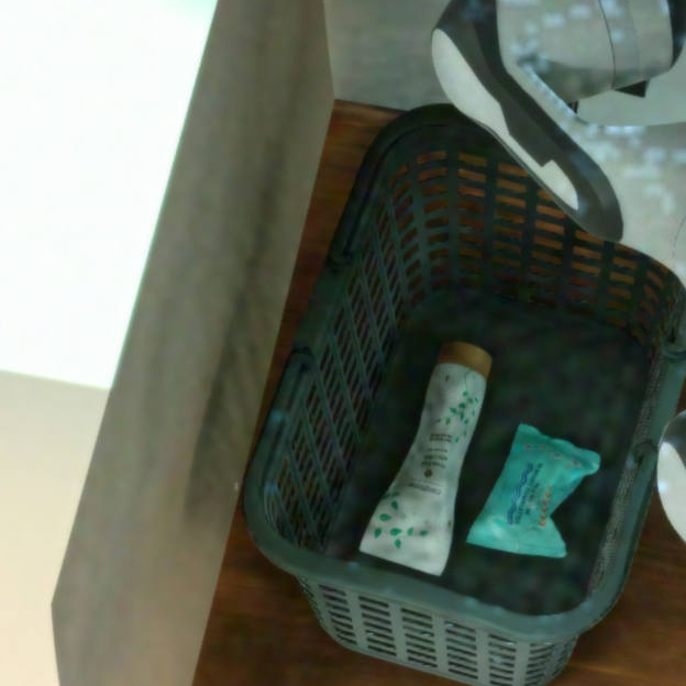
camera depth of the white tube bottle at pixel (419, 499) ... 7 feet
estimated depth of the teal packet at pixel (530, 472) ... 7 feet
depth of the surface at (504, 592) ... 7 feet
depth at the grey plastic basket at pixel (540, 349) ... 8 feet
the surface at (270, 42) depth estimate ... 7 feet
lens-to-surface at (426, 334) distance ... 8 feet
